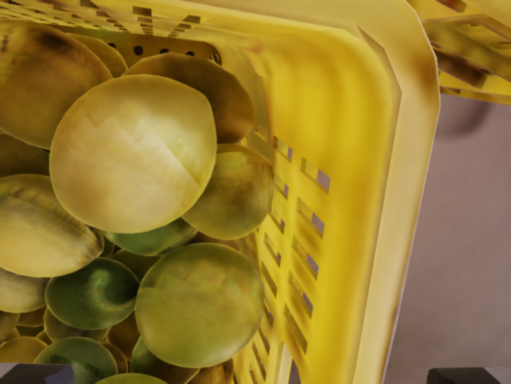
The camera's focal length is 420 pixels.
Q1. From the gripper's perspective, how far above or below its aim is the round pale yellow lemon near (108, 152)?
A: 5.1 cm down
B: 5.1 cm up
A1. B

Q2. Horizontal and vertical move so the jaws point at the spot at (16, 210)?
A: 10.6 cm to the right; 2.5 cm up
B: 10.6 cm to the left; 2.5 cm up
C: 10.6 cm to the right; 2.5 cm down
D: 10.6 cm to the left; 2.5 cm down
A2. B

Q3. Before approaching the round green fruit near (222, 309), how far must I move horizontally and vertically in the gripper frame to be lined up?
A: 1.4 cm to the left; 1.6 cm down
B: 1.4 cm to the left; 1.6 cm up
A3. A

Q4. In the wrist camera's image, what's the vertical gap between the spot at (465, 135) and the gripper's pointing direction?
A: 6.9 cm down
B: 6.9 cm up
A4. B

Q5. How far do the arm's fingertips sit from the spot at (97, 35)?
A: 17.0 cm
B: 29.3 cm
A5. B

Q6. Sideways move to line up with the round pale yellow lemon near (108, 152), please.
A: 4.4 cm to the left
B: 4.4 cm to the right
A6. A

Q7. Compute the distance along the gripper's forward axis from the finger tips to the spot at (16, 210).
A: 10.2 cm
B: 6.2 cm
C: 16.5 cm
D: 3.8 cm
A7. A

